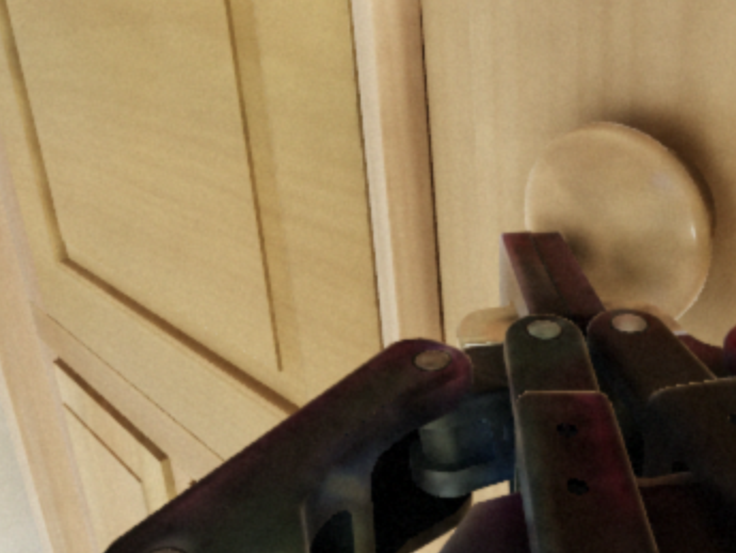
distance camera point <252, 56>
(1) 214 millimetres (2) 313 millimetres
(2) 313 millimetres
I'd like to know which is nearer the camera: point <82, 180> or point <472, 543>.
(1) point <82, 180> (2) point <472, 543>
(2) point <472, 543>
Measure how far point <472, 543> and point <82, 180> are from each other.
(1) 249 millimetres (2) 446 millimetres
(2) 446 millimetres
How far is point <122, 376> from me, looking through this camera?
(1) 549 millimetres (2) 1950 millimetres (3) 1035 millimetres
(1) 549 millimetres
Is point <446, 449> out past 200 millimetres from the camera?
(1) No (2) Yes
(1) No
From this vantage point, how far off is point <195, 543>?
(1) 92 millimetres (2) 51 millimetres
(1) 92 millimetres
How far away does point <500, 351> sit from the point where this was shot?
(1) 251 millimetres (2) 134 millimetres (3) 473 millimetres
(2) 134 millimetres
I'd like to know the distance between point <500, 351> and point <195, 543>.
(1) 60 millimetres (2) 23 millimetres (3) 14 millimetres (4) 37 millimetres
(1) 60 millimetres
